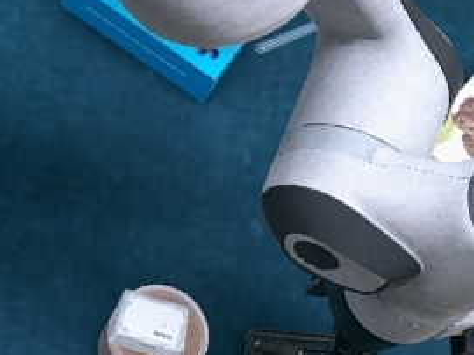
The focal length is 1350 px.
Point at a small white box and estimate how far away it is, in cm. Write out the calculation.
Location: (144, 324)
Edge pixels: (114, 315), (185, 335)
Apparent span = √((185 - 114)² + (335 - 315)²) = 74 px
Actual span ≈ 6.1 cm
Depth = focal length · actual span / apparent span = 1350 · 6.1 / 74 = 111.3 cm
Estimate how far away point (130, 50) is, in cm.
124.5
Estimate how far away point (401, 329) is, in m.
0.94
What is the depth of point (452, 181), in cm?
81.7
